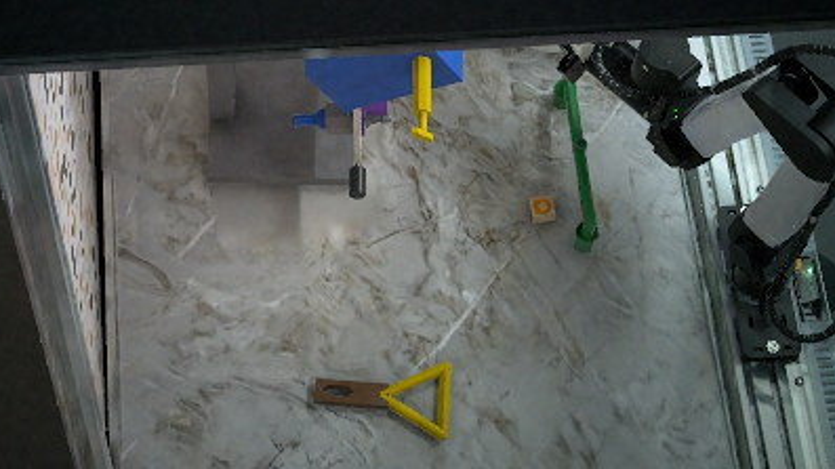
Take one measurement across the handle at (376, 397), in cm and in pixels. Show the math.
True size ≈ 15.6 cm
Endpoints: (315, 395), (450, 401)
Apparent size = sqrt((450 - 315)^2 + (401 - 395)^2) = 135 px
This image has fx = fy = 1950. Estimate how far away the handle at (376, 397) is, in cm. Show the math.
Depth = focal length * true size / apparent size = 1950 * 15.6 / 135 = 225.3 cm
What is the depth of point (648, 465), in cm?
224.3
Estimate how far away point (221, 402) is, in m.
2.264
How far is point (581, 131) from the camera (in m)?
2.380
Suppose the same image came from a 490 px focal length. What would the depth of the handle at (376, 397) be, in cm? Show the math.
Depth = focal length * true size / apparent size = 490 * 15.6 / 135 = 56.6 cm
